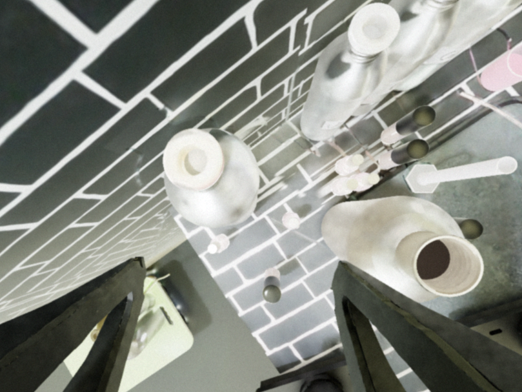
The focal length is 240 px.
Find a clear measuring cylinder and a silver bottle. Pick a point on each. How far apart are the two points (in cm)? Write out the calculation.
Clear measuring cylinder: pixel (421, 174), depth ~ 35.2 cm
Silver bottle: pixel (347, 86), depth ~ 21.4 cm
Offset in the image plane ~ 18.6 cm
Depth offset = 35.2 - 21.4 = 13.8 cm
Straight-line distance = sqrt(offset in the image plane**2 + depth offset**2) = sqrt(18.6**2 + 13.8**2) = 23.2 cm
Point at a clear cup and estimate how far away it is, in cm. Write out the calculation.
Location: (521, 70)
Edge pixels: (507, 53), (521, 80)
Size in the image = sqrt((521 - 507)**2 + (80 - 53)**2) = 30 px
Physical size ~ 4.1 cm
Depth = focal length * physical size / size in the image = 240 * 4.1 / 30 = 32.8 cm
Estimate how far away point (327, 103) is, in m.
0.25
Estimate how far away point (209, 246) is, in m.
0.35
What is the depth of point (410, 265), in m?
0.15
